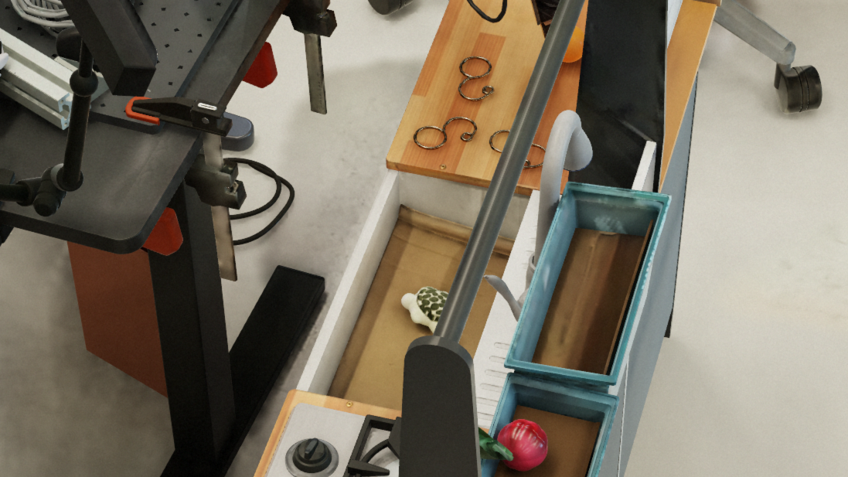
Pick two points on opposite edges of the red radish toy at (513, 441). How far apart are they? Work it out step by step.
True size ~ 4.1 cm
Edges: (512, 422), (515, 469)
Size in the image = sqrt((515 - 512)**2 + (469 - 422)**2) = 47 px
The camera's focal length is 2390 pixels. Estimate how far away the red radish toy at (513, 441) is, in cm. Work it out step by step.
Depth = focal length * true size / size in the image = 2390 * 4.1 / 47 = 208.5 cm
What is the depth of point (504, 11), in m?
2.326
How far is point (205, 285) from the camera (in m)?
2.762
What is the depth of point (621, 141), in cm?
243.6
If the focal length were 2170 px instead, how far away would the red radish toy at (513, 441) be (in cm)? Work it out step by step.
Depth = focal length * true size / size in the image = 2170 * 4.1 / 47 = 189.3 cm
